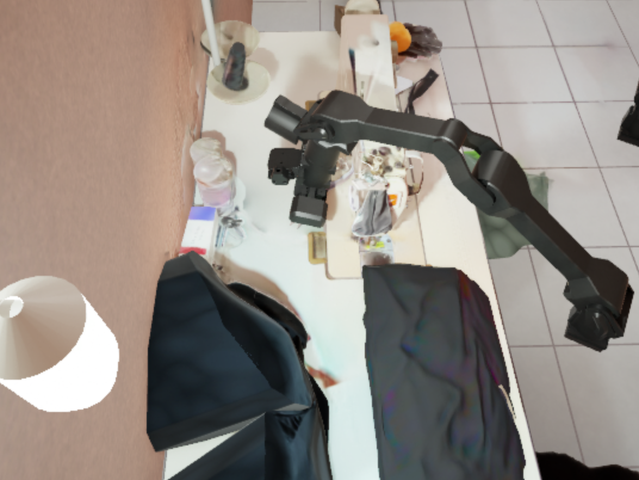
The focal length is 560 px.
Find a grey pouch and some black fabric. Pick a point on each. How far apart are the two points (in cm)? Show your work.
Grey pouch: pixel (372, 211), depth ~ 85.6 cm
Black fabric: pixel (440, 312), depth ~ 92.6 cm
Difference in the image plane ~ 20.3 cm
Depth difference = 92.6 - 85.6 = 7.0 cm
Straight-line distance = sqrt(difference in the image plane**2 + depth difference**2) = sqrt(20.3**2 + 7.0**2) = 21.5 cm
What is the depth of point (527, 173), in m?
2.091
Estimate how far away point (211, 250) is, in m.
0.990
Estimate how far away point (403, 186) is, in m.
0.848
